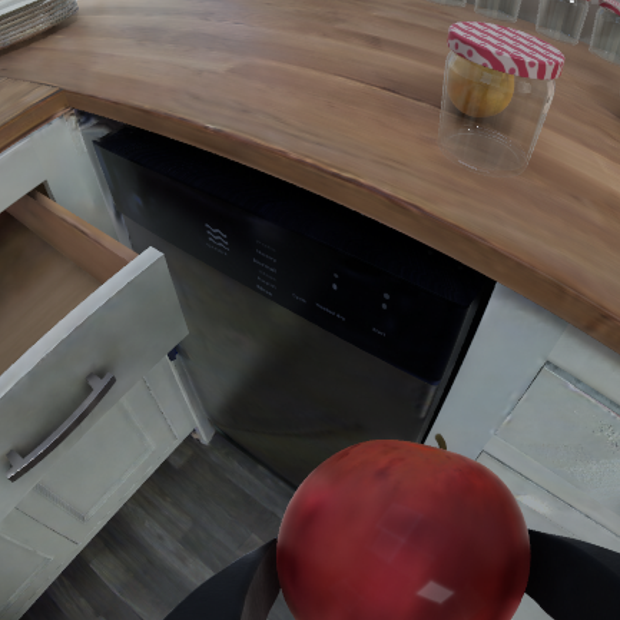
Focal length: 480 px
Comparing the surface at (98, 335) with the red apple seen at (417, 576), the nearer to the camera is the red apple seen at (417, 576).
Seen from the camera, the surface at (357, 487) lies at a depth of 11 centimetres.
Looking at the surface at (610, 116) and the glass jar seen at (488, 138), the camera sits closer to the glass jar seen at (488, 138).
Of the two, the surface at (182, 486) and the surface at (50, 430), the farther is the surface at (182, 486).
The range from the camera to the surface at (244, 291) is 51 centimetres.
